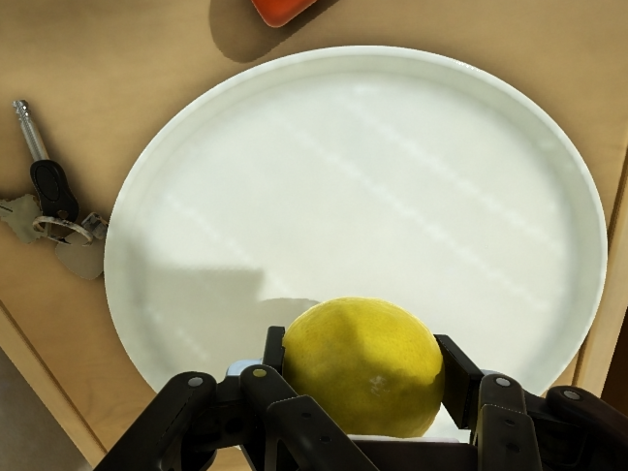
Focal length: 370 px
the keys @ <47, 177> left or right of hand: left
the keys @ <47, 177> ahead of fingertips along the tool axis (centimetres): 3.5
